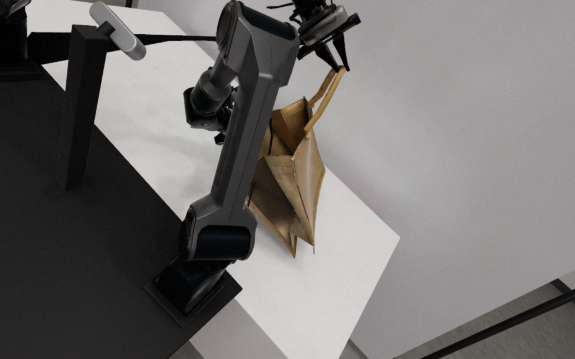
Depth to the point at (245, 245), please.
About 0.452 m.
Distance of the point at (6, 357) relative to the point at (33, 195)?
About 0.247 m.
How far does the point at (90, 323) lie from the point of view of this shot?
About 0.439 m.
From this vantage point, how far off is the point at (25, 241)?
About 0.467 m.
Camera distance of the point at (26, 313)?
About 0.412 m.
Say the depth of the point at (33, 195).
About 0.517 m.
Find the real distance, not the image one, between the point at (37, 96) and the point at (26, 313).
About 0.460 m.
